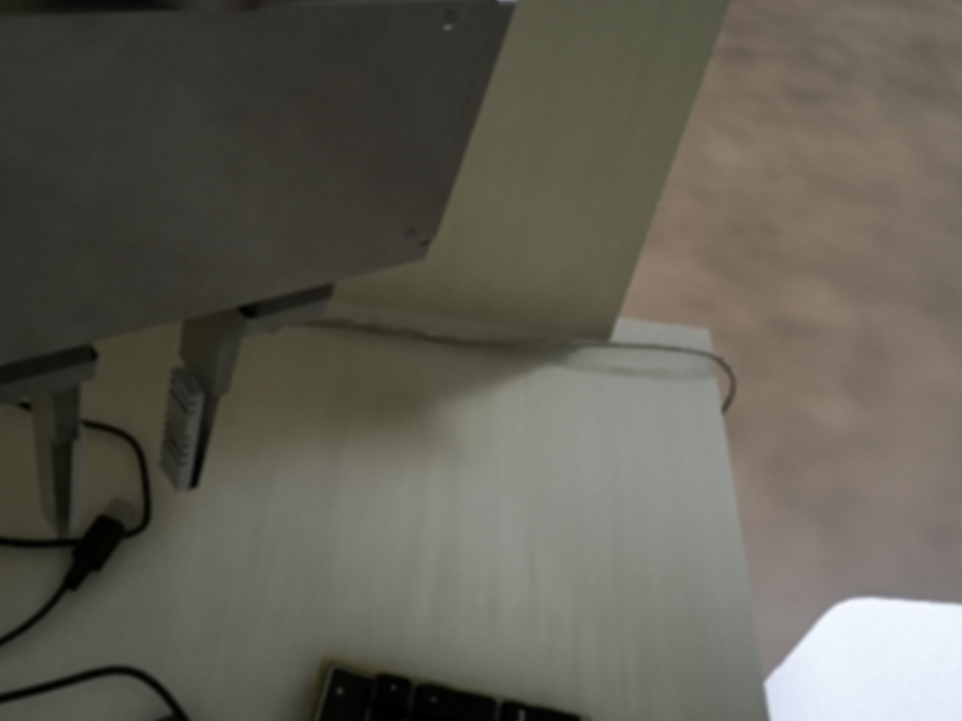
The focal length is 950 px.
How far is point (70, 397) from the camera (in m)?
0.226
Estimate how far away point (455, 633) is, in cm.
45.3
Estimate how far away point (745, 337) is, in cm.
171.9
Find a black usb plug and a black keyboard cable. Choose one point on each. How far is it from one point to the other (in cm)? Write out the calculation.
Black usb plug: at (112, 518), depth ~ 46.3 cm
Black keyboard cable: at (38, 689), depth ~ 36.7 cm
Gap in the image plane ~ 5.3 cm
Depth gap = 46.3 - 36.7 = 9.6 cm
Distance = sqrt(gap in the image plane**2 + depth gap**2) = sqrt(5.3**2 + 9.6**2) = 11.0 cm
